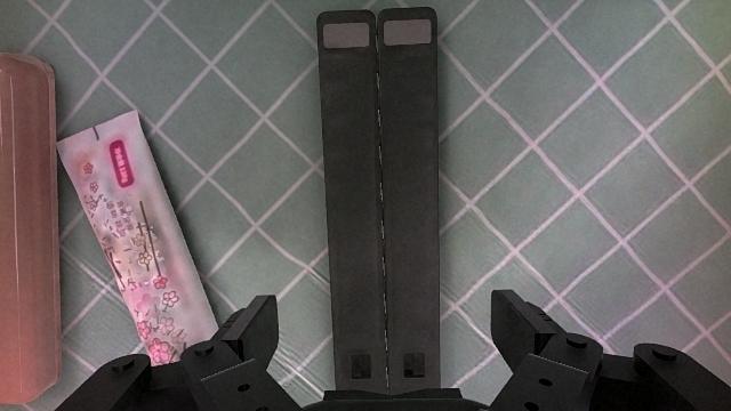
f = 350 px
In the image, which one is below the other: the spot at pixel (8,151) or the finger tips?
The finger tips appear below the spot at pixel (8,151) in the image.
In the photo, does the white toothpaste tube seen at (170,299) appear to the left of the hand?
yes
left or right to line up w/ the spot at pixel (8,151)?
left
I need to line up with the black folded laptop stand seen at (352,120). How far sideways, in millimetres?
From here, 15 millimetres to the left.
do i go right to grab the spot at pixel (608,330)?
yes
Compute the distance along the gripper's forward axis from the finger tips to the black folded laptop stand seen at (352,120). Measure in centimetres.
4.5 centimetres.
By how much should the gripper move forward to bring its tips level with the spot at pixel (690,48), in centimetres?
6.2 centimetres ahead.
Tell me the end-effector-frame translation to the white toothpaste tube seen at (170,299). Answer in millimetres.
It's 111 millimetres to the left, 13 millimetres down and 37 millimetres forward.
